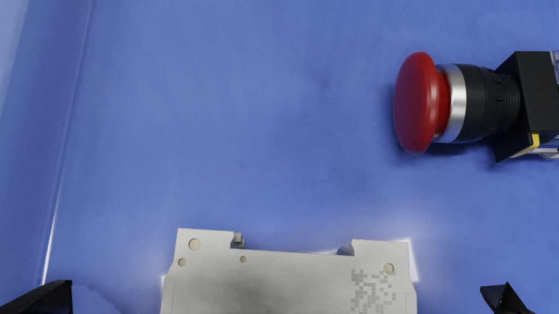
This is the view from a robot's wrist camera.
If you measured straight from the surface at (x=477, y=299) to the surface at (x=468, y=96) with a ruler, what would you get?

7.5 cm.

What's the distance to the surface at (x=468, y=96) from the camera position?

15.8 cm.

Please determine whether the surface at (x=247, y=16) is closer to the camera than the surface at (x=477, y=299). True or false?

False.

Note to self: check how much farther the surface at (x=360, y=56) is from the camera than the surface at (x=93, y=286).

2.8 cm.

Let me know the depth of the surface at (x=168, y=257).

17.6 cm.

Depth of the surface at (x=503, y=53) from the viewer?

20.1 cm.

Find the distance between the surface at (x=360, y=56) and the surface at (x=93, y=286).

14.0 cm.

